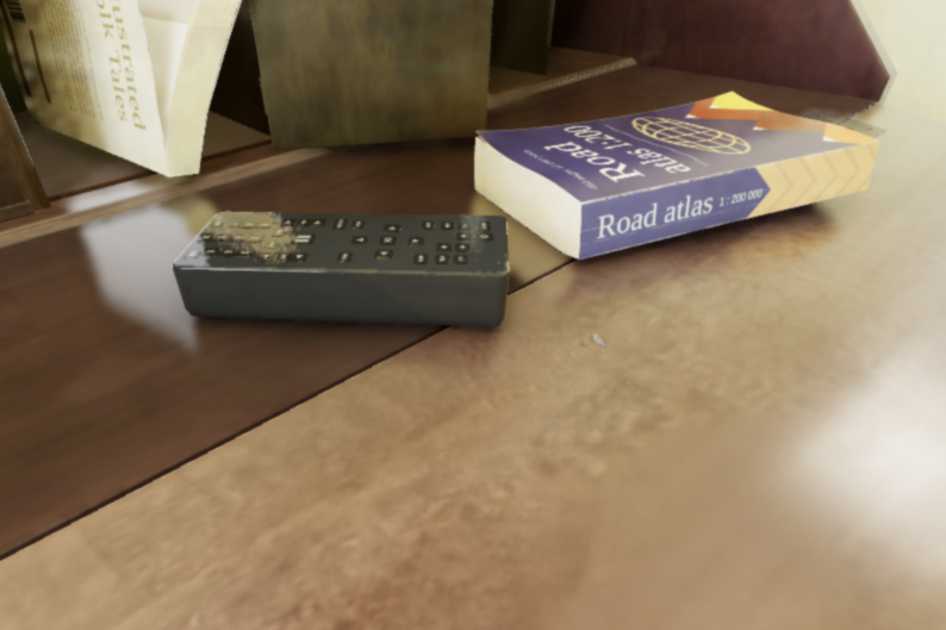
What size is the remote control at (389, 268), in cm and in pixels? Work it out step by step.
Actual size ≈ 13.5 cm
Endpoints: (172, 263), (508, 271)
Apparent size = √((508 − 172)² + (271 − 263)²) = 336 px
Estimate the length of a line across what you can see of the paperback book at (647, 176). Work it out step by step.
Actual size ≈ 20.8 cm
Endpoints: (490, 201), (879, 141)
Apparent size = √((879 − 490)² + (201 − 141)²) = 394 px
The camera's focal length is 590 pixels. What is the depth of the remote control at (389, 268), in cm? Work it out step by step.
Depth = focal length × actual size ÷ apparent size = 590 × 13.5 ÷ 336 = 23.7 cm
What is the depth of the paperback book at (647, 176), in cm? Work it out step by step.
Depth = focal length × actual size ÷ apparent size = 590 × 20.8 ÷ 394 = 31.1 cm
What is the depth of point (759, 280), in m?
0.28
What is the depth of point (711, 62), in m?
0.55
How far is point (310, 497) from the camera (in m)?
0.18
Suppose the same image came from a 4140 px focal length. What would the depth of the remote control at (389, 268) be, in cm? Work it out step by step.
Depth = focal length × actual size ÷ apparent size = 4140 × 13.5 ÷ 336 = 166.3 cm
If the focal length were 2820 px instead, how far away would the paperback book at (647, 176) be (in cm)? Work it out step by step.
Depth = focal length × actual size ÷ apparent size = 2820 × 20.8 ÷ 394 = 148.9 cm
